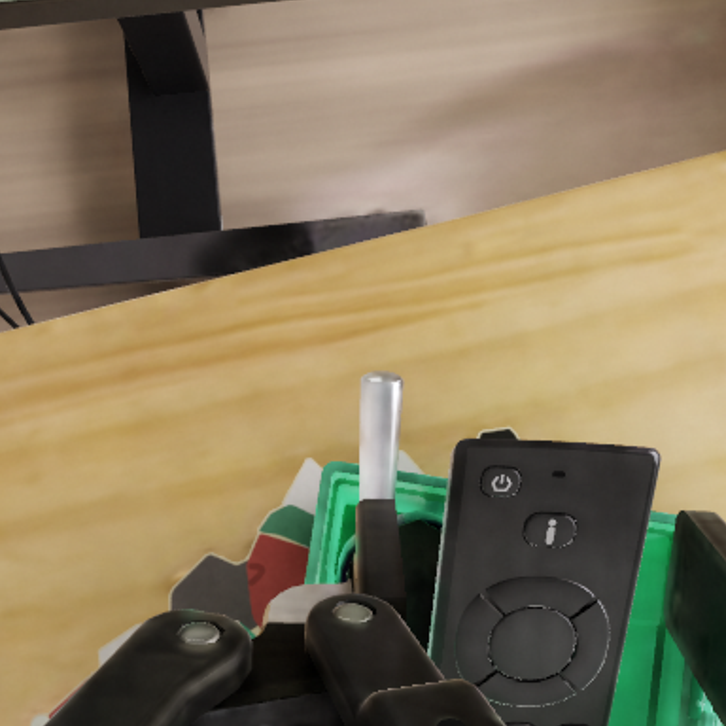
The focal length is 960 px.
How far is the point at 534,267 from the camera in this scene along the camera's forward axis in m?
0.26

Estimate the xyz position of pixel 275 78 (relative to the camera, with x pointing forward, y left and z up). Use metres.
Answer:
(1.272, 0.116, 0.375)

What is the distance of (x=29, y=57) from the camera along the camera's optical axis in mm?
1271

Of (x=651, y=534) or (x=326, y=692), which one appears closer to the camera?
(x=326, y=692)

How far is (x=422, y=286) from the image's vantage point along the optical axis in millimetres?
256

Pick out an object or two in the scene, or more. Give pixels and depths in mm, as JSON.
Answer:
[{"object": "teaspoon", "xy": [386, 392], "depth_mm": 175}]

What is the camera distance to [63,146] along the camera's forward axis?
4.111 ft

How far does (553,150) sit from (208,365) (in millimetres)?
1087

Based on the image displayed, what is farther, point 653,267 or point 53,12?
point 53,12

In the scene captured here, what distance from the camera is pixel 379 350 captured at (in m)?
0.25

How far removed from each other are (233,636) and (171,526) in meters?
0.14

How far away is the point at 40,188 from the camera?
1.24 meters

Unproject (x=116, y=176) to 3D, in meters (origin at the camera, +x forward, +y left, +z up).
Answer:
(1.248, 0.321, 0.243)

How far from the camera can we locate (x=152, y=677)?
0.10m

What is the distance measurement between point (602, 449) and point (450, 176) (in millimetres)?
1118

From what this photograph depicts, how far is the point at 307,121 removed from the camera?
126.3cm

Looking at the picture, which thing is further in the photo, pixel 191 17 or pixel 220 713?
pixel 191 17

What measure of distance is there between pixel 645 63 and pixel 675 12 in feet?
0.27
